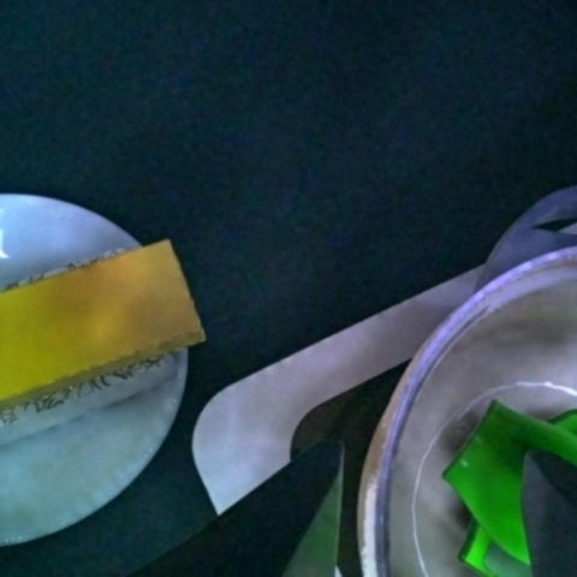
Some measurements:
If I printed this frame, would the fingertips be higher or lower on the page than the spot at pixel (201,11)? Lower.
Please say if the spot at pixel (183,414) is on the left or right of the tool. Left.
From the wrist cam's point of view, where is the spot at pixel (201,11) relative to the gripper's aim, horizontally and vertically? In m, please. Left: 0.075m, then up: 0.095m.
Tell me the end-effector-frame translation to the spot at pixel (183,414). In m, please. Left: 0.069m, then down: 0.031m, then forward: 0.091m.
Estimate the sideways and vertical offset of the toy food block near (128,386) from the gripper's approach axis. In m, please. Left: 0.077m, then down: 0.013m.
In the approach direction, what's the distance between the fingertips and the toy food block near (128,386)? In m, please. 0.070m.
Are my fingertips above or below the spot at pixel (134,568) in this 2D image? Above.
